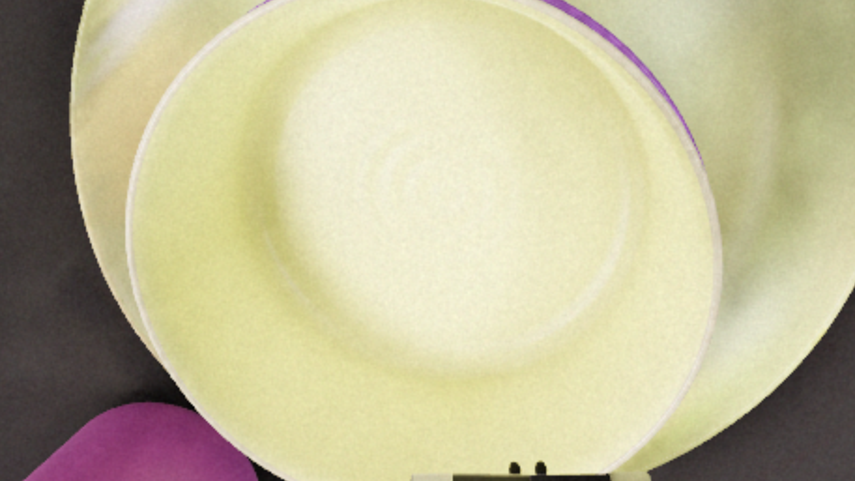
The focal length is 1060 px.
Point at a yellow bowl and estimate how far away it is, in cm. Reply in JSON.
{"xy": [386, 292], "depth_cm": 26.1}
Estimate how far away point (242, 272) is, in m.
0.250
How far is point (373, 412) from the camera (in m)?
0.251
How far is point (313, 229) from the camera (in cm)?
25.7
